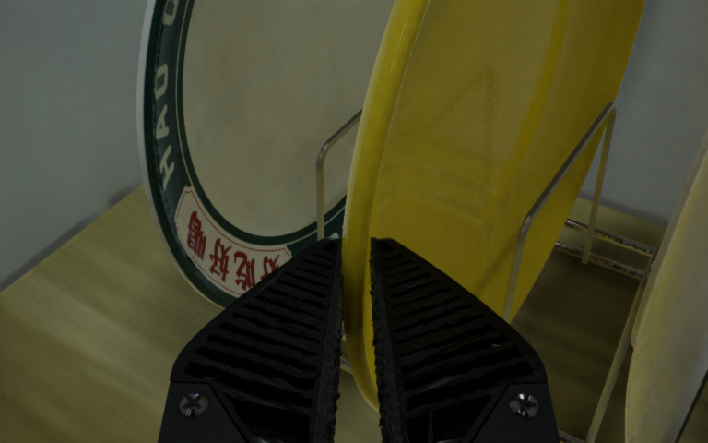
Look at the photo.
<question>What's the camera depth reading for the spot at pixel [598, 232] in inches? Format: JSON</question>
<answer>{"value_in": 12.3}</answer>
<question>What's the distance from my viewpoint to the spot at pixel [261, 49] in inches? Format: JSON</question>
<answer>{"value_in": 9.5}</answer>
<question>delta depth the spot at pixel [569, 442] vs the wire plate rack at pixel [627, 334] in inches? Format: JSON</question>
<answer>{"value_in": 1.3}</answer>
